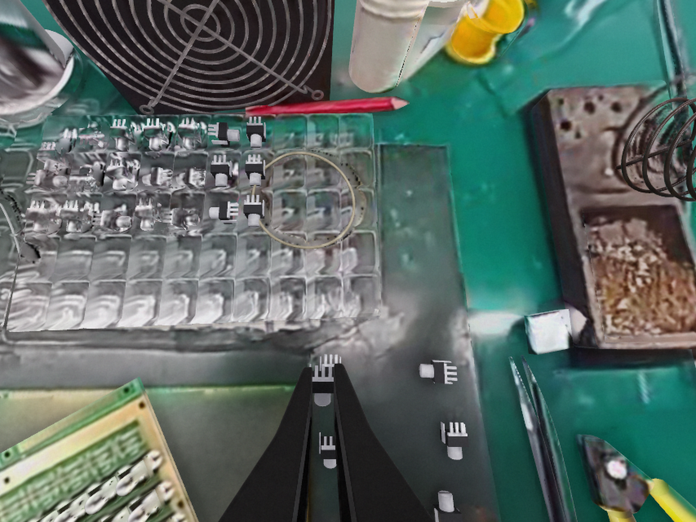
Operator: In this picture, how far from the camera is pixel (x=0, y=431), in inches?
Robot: ~5.2 inches.
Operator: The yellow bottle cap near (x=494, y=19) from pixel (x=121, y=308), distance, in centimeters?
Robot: ~29.8 centimeters.
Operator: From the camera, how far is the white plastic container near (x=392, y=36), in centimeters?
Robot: ~15.7 centimeters.
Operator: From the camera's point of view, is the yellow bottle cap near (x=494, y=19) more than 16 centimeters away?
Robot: Yep.
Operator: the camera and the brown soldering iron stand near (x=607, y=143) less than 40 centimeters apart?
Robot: Yep.
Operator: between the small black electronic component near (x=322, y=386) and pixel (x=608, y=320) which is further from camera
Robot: Pixel (x=608, y=320).
